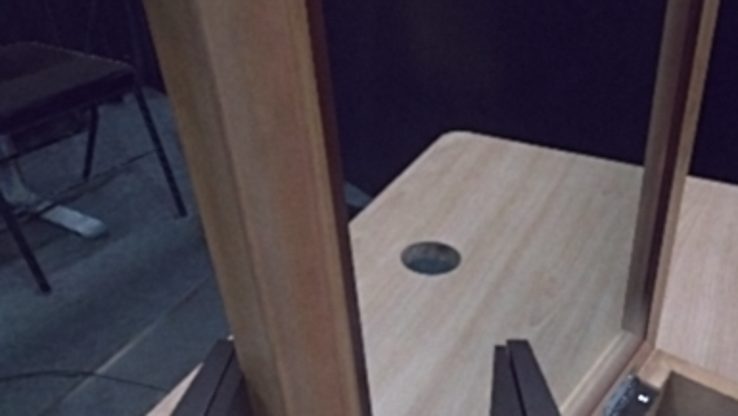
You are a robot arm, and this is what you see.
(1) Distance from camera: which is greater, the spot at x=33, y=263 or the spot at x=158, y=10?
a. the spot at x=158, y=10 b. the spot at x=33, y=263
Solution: b
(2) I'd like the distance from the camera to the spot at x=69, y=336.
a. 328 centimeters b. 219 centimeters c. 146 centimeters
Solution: c
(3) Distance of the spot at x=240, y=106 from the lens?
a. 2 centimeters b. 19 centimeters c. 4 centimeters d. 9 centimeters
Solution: d
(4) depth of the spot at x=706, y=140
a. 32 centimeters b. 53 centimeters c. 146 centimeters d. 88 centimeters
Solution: c
